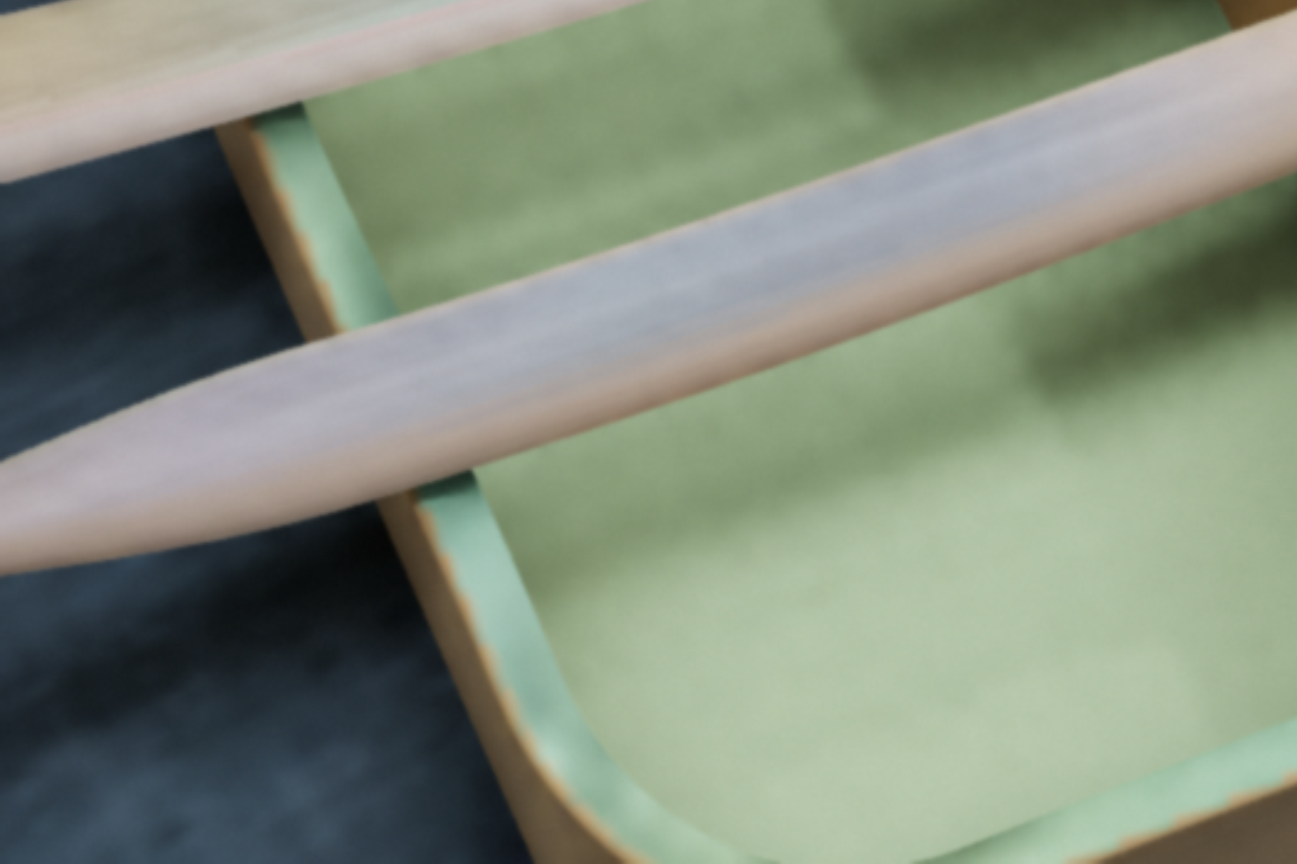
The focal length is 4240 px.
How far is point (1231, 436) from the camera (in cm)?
45.8
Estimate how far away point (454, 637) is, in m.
0.429
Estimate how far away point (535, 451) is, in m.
0.450
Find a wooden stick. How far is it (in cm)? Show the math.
Pixel: (850, 231)
Edge pixels: (774, 193), (827, 348)
Apparent size = sqrt((827 - 774)**2 + (348 - 193)**2) = 164 px
True size ~ 1.5 cm
Depth = focal length * true size / apparent size = 4240 * 1.5 / 164 = 38.8 cm
